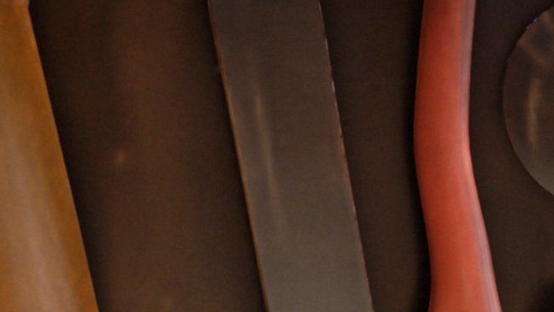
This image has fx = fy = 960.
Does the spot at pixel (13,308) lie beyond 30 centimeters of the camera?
nope

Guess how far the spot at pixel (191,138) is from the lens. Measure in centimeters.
approximately 22.2 centimeters

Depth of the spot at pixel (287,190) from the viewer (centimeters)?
approximately 21.4 centimeters

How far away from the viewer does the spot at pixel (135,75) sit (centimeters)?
approximately 22.1 centimeters

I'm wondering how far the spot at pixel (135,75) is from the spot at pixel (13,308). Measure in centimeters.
approximately 6.9 centimeters

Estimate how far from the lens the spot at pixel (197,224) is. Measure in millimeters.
approximately 221 millimeters

